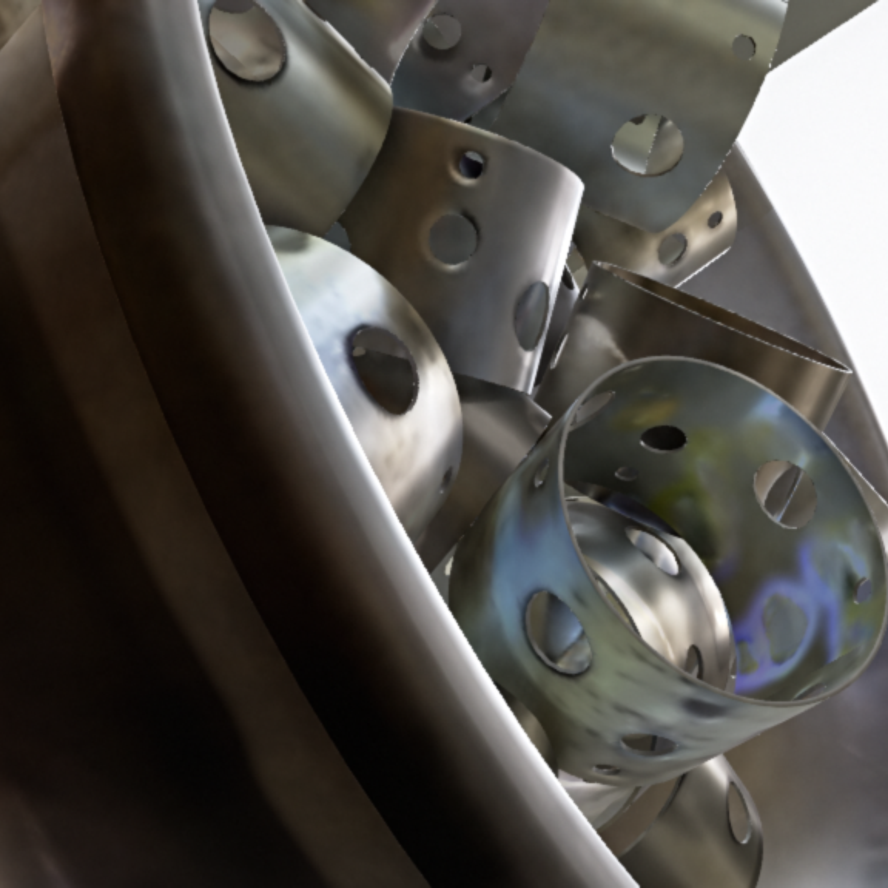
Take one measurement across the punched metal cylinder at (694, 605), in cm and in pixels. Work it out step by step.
Actual size ~ 9.3 cm
Endpoints: (556, 422), (781, 721)
Size in the image = sqrt((781 - 556)**2 + (721 - 422)**2) = 374 px
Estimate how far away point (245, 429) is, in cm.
18.1
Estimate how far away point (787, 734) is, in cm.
52.2
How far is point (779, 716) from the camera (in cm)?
29.1
